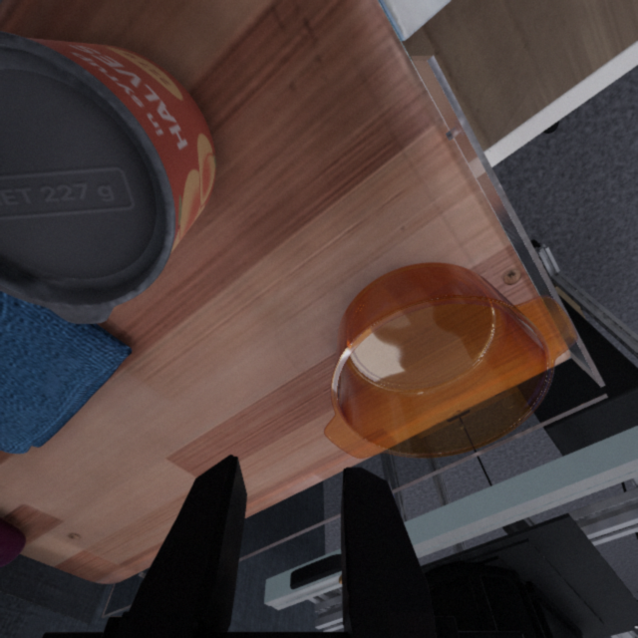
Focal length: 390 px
Please work out how wide the orange container at pixel x=472, y=381 is. I need it in inches. -> 3.4 inches.
Looking at this photo, what's the depth of the orange container at pixel x=472, y=381, in inches? -> 7.7 inches.
